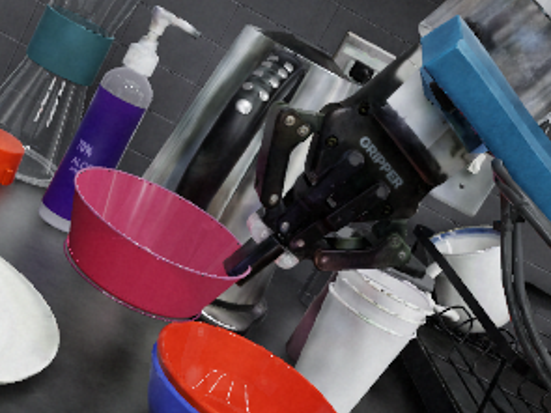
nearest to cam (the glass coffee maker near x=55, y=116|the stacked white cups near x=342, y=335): The stacked white cups
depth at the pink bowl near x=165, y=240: 62.3 centimeters
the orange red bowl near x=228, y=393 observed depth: 66.8 centimeters
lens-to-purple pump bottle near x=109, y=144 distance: 81.8 centimeters
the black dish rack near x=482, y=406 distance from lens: 75.4 centimeters
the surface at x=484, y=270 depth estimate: 100.9 centimeters
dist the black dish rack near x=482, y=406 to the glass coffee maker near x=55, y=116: 46.7 centimeters
